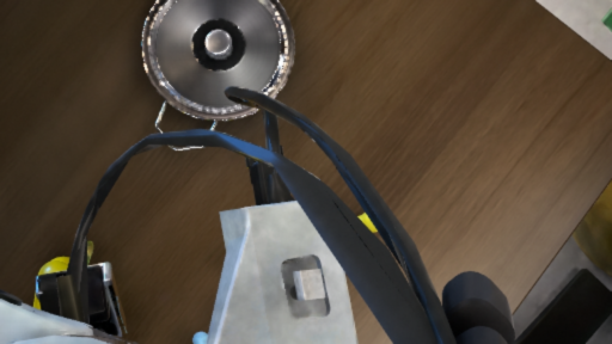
| the silver pot at (146,31) to the spot at pixel (231,106) straight line | 73 mm |
| the spot at pixel (231,106) depth (from camera) | 579 mm |
| estimated 3D distance, the spot at pixel (181,336) to the spot at pixel (25,126) | 174 mm |
| distance from camera to the silver pot at (146,31) | 578 mm |
| distance from camera to the spot at pixel (181,336) | 585 mm |
| the spot at pixel (25,126) distance to camera | 594 mm |
